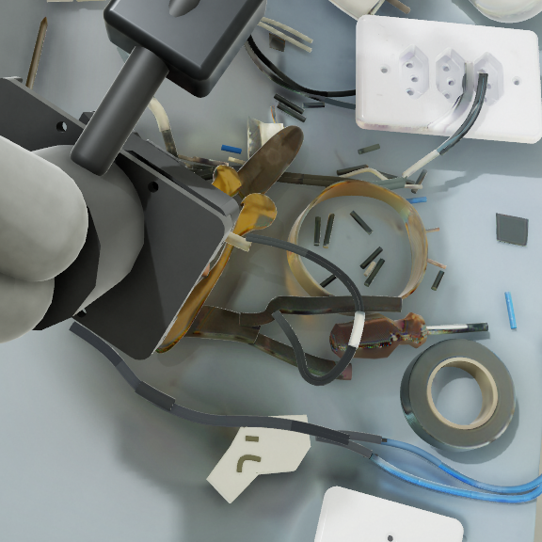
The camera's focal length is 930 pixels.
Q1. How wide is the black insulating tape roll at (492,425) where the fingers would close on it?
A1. Approx. 67 mm.

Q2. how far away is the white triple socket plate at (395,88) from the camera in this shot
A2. Approx. 569 mm.

